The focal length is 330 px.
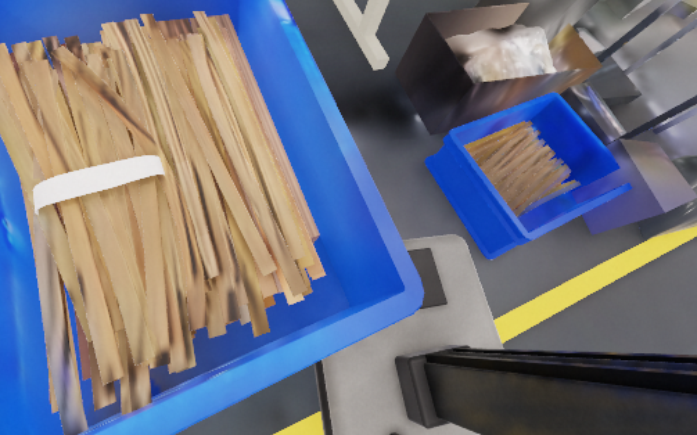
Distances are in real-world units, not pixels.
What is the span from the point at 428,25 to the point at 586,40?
1132 mm

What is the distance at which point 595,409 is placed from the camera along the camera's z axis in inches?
15.97

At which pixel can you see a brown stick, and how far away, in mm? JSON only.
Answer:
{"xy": [270, 227], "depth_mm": 389}

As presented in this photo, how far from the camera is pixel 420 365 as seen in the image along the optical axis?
0.744 meters

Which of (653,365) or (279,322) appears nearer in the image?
(653,365)

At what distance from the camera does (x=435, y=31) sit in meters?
1.154

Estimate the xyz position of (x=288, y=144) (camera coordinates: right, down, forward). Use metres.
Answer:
(-0.108, -0.129, 0.543)

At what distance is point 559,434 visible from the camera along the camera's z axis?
0.454 m

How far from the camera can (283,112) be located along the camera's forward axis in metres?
0.513

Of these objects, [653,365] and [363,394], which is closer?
[653,365]

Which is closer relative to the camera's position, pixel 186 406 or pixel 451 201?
pixel 186 406

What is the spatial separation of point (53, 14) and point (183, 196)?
0.381 m

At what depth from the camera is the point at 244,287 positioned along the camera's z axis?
368 millimetres

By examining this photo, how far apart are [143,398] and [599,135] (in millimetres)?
1562

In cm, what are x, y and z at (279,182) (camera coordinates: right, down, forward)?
(-9.5, -4.9, 41.8)

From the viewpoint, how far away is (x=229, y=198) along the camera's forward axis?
385 mm

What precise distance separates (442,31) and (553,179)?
71.5 cm

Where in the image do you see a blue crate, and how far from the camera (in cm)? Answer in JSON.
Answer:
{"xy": [549, 121], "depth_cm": 139.2}

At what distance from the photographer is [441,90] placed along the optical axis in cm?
122.4
